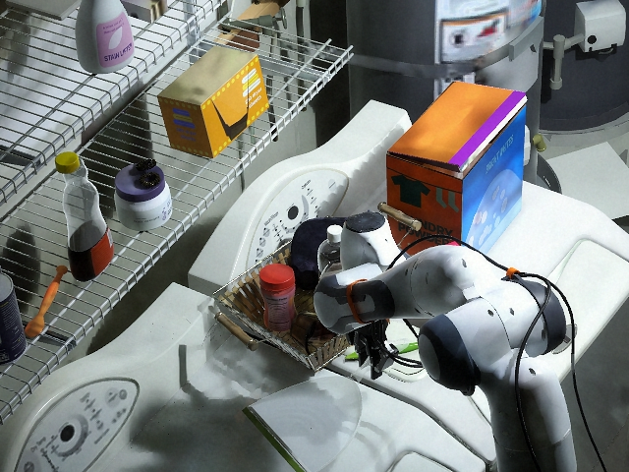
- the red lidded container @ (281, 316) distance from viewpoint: 10.6 feet
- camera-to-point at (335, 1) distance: 13.5 feet
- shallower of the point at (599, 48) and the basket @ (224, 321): the basket @ (224, 321)
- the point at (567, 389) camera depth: 11.0 feet
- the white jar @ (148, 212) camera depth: 10.0 feet
